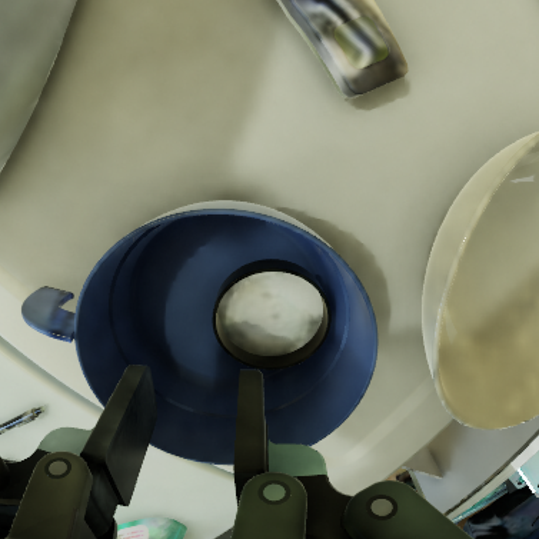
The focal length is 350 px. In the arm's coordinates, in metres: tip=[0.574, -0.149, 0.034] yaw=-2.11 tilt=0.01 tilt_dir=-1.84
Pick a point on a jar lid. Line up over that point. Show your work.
Jar lid: pixel (252, 326)
Spot straight below the gripper: (214, 304)
Gap right in the image ≈ 0.017 m
Gap up in the image ≈ -0.009 m
Image right, in the arm's axes = (cos(yaw), sin(yaw)) = (cos(-2.11), sin(-2.11)) = (-0.513, -0.858)
Image up, in the arm's axes = (-sin(yaw), cos(yaw)) = (0.858, -0.513)
Move = gap right × image right + gap up × image up = 0.017 × (-0.513, -0.858) + (-0.009) × (0.858, -0.513) = (-0.016, -0.010) m
New position = tip + move = (0.574, -0.149) + (-0.016, -0.010) = (0.558, -0.159) m
Length of the move = √((-0.016)² + (-0.010)²) = 0.019 m
Lined up already (within 0.02 m)? 0.019 < 0.02, so yes
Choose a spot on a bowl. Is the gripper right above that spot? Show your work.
Bowl: pixel (496, 319)
Spot straight below the gripper: (214, 304)
Gap right in the image ≈ 0.154 m
Gap up in the image ≈ -0.016 m
Image right, in the arm's axes = (cos(yaw), sin(yaw)) = (cos(-2.11), sin(-2.11)) = (-0.513, -0.858)
Image up, in the arm's axes = (-sin(yaw), cos(yaw)) = (0.858, -0.513)
Move = gap right × image right + gap up × image up = 0.154 × (-0.513, -0.858) + (-0.016) × (0.858, -0.513) = (-0.093, -0.124) m
New position = tip + move = (0.574, -0.149) + (-0.093, -0.124) = (0.481, -0.273) m
Length of the move = √((-0.093)² + (-0.124)²) = 0.155 m
Lined up (within 0.02 m)? 0.155 ≥ 0.02, so no
